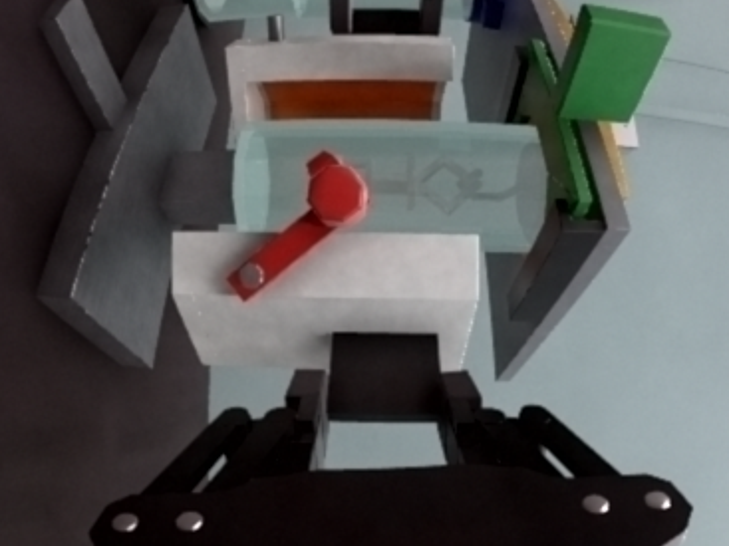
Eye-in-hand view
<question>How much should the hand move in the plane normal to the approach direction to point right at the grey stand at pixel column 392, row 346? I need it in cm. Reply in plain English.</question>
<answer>The alignment correction needed for the grey stand at pixel column 392, row 346 in the gripper's own frame is 0.3 centimeters to the right and 1.2 centimeters up.</answer>
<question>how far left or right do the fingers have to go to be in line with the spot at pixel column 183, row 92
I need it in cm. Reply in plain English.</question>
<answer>About 12.6 centimeters to the left, I think.</answer>
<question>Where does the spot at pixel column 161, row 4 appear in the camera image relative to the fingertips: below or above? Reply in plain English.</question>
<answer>In the camera image, the spot at pixel column 161, row 4 is above the fingertips.</answer>
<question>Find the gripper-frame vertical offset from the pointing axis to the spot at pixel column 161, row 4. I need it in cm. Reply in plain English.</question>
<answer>The up/down offset of the spot at pixel column 161, row 4 from the tool axis, in the gripper's own frame, is 18.0 centimeters up.</answer>
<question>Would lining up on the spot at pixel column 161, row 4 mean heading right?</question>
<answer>no</answer>
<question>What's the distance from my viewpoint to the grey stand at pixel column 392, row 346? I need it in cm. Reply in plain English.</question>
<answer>The camera is 13.8 centimeters from the grey stand at pixel column 392, row 346.</answer>
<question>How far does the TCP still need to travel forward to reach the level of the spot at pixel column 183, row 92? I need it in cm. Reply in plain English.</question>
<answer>Estimated 20.3 centimeters.</answer>
